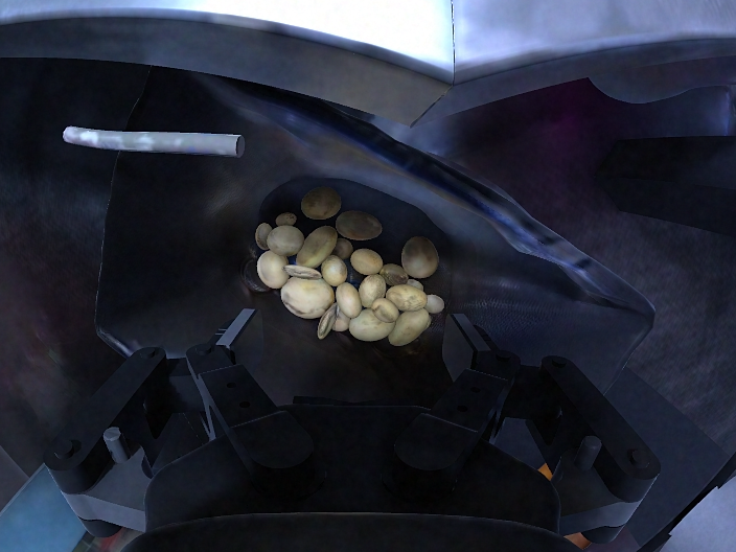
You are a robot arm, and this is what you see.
The segment joining the potato at 339,275 and pixel 191,47 has a length of 356 mm.
Along the camera's viewing axis, the potato at 339,275 is 438 mm out.
Between pixel 637,200 and pixel 191,47, the nearer to the camera turns out to be pixel 191,47.
